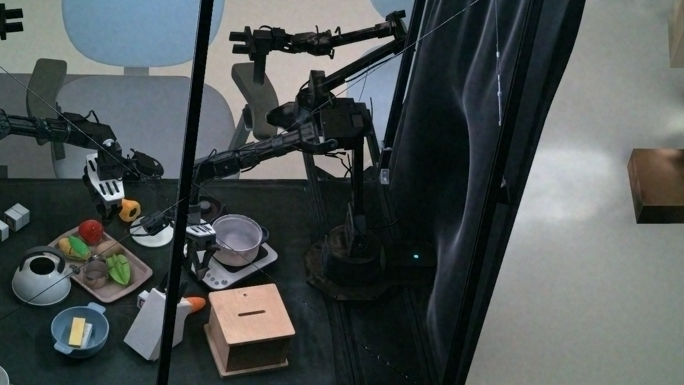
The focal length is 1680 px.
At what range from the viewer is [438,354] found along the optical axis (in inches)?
141.43

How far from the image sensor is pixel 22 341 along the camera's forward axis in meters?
3.512

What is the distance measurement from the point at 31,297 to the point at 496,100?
1.103 meters

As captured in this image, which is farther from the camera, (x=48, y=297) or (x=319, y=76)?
(x=319, y=76)

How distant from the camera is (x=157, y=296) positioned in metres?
3.487

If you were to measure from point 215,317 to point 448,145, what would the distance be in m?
0.638

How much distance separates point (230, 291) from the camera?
3.557 meters

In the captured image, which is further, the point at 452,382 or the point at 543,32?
the point at 452,382

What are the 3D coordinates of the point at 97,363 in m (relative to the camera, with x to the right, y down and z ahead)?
(-0.508, 0.355, 3.500)

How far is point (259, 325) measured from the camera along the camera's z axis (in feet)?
11.473

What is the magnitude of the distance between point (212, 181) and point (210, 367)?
0.578 m

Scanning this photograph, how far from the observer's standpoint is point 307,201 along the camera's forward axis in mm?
3959

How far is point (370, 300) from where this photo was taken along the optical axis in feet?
12.188

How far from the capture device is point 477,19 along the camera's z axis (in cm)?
337.6

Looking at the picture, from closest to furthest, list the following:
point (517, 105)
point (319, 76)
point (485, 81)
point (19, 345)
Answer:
point (517, 105), point (485, 81), point (19, 345), point (319, 76)

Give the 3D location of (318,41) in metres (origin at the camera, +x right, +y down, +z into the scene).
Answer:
(-0.056, -0.351, 3.918)

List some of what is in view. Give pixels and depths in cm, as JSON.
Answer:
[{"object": "wooden box", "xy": [249, 340], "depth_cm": 346.2}, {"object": "steel biscuit cutter", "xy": [100, 281], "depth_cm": 363.5}, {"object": "yellow block", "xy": [78, 338], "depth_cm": 348.7}, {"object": "corn", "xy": [73, 247], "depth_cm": 367.5}, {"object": "green toy food", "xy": [119, 265], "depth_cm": 365.2}, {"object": "white kettle", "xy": [40, 274], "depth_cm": 365.5}]

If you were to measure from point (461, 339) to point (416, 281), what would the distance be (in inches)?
17.83
